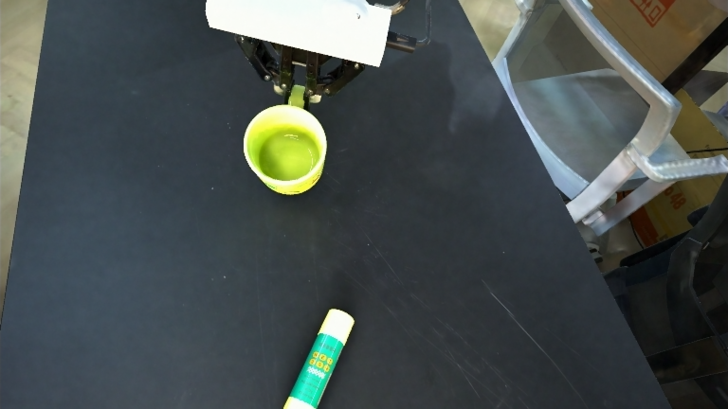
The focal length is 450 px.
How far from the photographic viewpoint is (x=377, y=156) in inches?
24.99

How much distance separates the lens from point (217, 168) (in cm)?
57.8

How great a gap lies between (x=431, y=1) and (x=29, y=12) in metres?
1.586

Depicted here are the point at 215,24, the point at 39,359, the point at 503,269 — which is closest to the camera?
the point at 215,24

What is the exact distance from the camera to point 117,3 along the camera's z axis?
699 millimetres

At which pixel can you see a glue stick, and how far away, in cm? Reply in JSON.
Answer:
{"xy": [310, 394], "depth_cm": 43.2}

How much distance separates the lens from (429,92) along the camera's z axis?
0.722m

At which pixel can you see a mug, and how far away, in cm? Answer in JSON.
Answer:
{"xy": [274, 148], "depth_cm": 55.4}

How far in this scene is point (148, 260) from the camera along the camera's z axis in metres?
0.501

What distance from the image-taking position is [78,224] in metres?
0.507

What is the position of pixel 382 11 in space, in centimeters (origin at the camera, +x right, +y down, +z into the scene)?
(1.4, -14.5, 33.6)

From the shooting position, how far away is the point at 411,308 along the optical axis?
0.527m

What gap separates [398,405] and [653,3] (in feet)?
4.964

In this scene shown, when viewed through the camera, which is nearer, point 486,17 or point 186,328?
point 186,328

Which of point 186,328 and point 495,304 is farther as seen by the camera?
point 495,304

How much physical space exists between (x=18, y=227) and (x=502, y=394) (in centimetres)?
56.6

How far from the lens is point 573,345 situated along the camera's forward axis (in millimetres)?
540

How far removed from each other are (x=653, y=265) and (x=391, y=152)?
62.4 centimetres

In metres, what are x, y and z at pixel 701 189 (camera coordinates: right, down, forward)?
(1.020, -0.044, 1.349)
